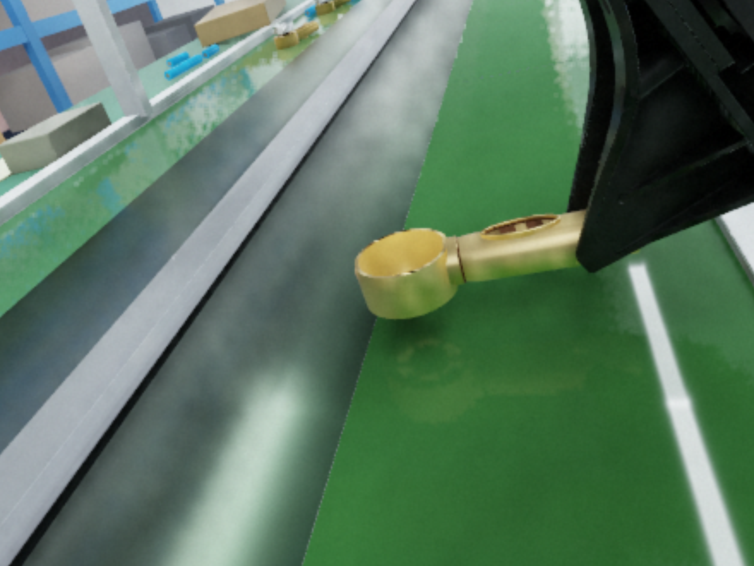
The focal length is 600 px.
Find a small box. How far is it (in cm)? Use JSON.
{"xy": [57, 144], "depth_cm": 80.1}
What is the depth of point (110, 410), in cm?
30.3
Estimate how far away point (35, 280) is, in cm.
49.8
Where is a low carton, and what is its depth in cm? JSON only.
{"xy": [220, 18], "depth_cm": 141.8}
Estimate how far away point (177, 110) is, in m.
0.941
